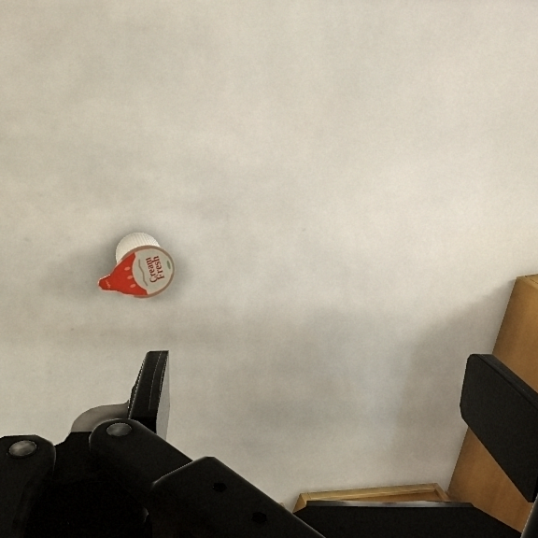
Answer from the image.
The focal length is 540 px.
In reality, the creamer cup is 37 mm wide.
From the lens, the creamer cup is about 318 mm away.
